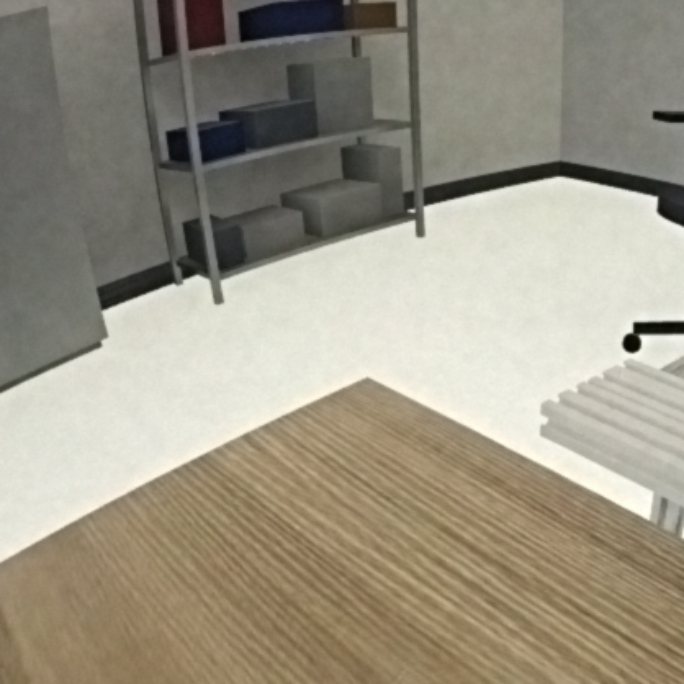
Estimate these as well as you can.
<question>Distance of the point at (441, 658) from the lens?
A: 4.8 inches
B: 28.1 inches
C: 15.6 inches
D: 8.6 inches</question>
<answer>D</answer>
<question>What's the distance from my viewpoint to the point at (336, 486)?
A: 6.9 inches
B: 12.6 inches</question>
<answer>B</answer>
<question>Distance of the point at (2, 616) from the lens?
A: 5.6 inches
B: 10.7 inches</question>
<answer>B</answer>
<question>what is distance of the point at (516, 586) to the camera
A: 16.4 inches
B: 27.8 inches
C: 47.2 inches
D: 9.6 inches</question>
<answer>D</answer>
